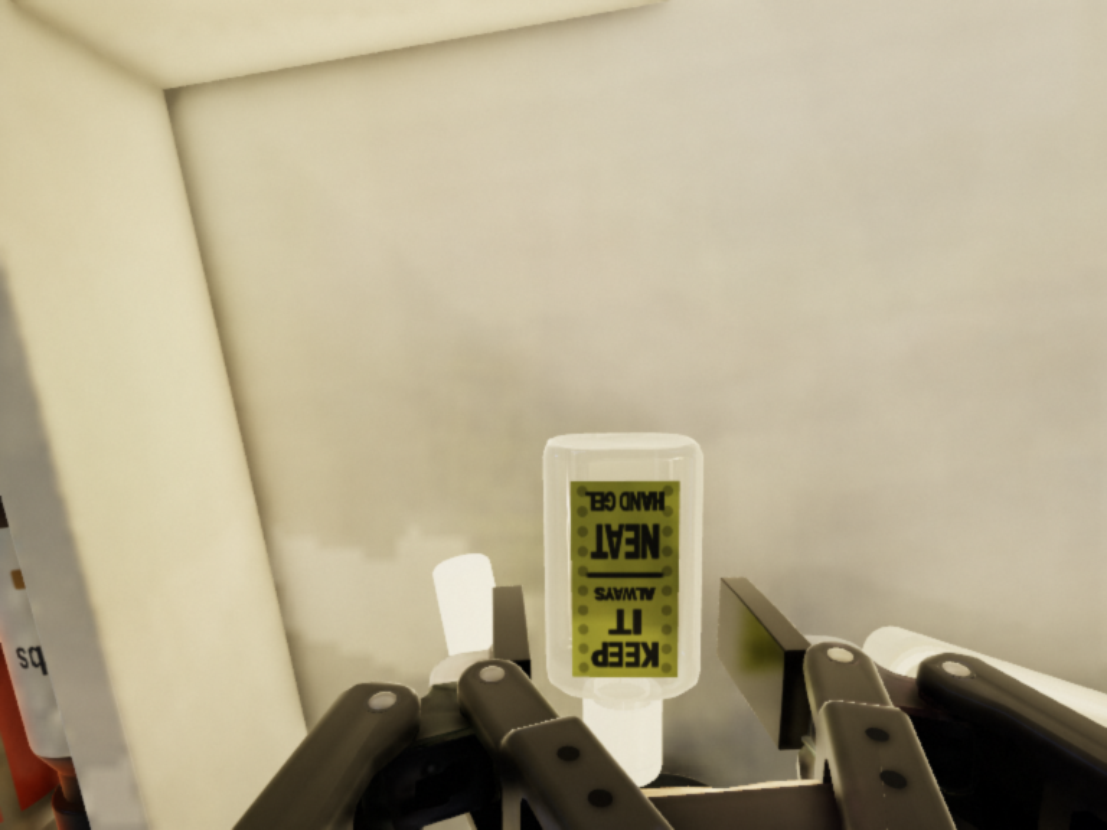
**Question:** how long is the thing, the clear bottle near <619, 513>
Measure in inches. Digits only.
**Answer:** 3.0

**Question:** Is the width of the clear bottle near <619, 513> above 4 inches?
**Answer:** no

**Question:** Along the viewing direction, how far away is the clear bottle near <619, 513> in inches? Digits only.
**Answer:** 6.8

